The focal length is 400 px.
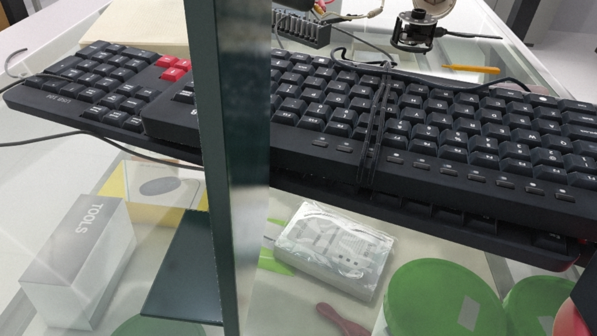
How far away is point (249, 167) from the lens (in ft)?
0.573

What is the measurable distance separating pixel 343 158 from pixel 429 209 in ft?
0.200

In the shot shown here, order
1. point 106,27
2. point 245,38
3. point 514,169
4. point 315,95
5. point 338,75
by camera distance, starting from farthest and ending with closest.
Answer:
point 106,27, point 338,75, point 315,95, point 514,169, point 245,38

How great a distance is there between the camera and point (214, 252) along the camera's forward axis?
157mm

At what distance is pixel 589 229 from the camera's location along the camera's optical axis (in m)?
0.218

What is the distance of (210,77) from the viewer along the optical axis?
109mm

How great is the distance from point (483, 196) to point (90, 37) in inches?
16.38

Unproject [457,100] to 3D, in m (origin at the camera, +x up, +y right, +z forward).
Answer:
(0.051, 0.121, 0.301)

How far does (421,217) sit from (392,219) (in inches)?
0.71

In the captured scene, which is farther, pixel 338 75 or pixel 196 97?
pixel 338 75

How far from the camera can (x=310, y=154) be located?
0.809 feet

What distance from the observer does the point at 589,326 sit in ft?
0.637

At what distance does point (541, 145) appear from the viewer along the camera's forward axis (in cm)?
26.0

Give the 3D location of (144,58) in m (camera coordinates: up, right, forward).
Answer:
(0.104, -0.146, 0.377)

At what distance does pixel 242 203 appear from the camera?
16.5 centimetres

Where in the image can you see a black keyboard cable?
[372,62]

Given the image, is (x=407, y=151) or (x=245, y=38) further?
(x=407, y=151)
